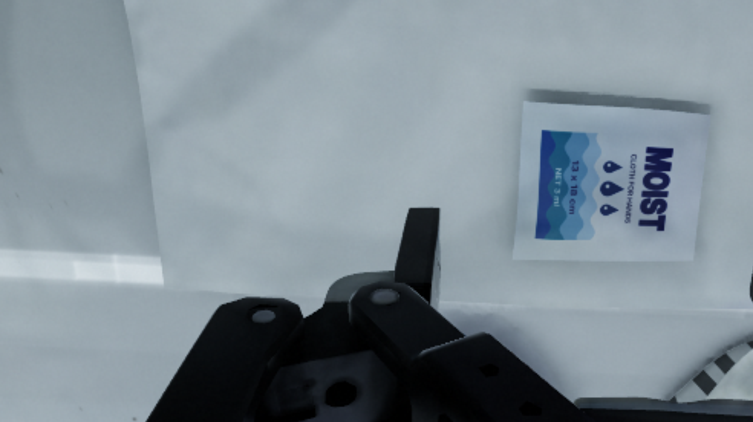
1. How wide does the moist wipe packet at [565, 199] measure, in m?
Somewhere near 0.058 m.
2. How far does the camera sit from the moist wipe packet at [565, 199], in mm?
Depth: 224 mm.
